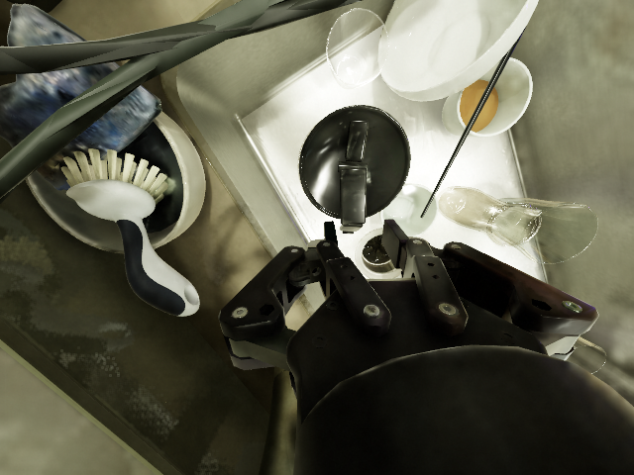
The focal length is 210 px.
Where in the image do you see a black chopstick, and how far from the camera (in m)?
[485,94], 0.270 m

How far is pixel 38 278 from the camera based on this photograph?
16.4 cm

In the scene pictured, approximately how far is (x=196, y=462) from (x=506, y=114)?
1.817ft

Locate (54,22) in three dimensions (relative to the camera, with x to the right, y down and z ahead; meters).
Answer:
(-0.137, -0.113, 0.112)

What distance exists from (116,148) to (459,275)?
0.251 metres

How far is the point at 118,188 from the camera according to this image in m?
0.157

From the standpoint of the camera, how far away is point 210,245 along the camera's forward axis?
0.230m

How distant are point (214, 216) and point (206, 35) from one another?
6.91 inches

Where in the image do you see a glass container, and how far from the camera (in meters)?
(511,231), 0.268 meters

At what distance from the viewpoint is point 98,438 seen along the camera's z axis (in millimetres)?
168

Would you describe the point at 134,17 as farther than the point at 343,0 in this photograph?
Yes

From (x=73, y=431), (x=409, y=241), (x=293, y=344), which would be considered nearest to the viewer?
(x=293, y=344)

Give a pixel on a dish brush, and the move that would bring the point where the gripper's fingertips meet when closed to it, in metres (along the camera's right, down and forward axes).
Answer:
(138,264), offset (-0.172, 0.026, -0.004)

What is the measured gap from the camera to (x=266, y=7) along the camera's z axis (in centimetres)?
6.8

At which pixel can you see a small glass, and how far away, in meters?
(360, 40), 0.288 meters

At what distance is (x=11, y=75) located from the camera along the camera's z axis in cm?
18.6

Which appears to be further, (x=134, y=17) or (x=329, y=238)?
(x=134, y=17)

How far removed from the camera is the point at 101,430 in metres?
0.172

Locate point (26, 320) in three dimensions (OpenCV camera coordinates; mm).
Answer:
(-205, 58, 150)

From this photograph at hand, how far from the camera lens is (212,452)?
21.9 centimetres
